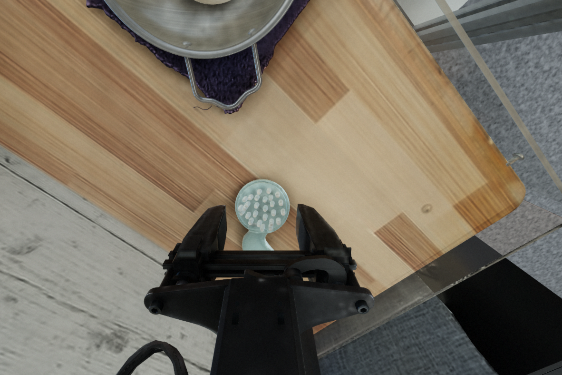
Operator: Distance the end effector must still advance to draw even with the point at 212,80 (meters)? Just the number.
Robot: 0.013
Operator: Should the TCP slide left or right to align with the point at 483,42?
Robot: right
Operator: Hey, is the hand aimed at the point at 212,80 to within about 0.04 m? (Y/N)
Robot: N
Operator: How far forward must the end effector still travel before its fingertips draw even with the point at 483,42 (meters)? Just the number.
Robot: 0.196
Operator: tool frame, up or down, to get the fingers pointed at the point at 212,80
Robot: up
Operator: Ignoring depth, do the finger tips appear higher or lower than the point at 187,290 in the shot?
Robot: higher
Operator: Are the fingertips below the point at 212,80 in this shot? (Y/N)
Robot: Y
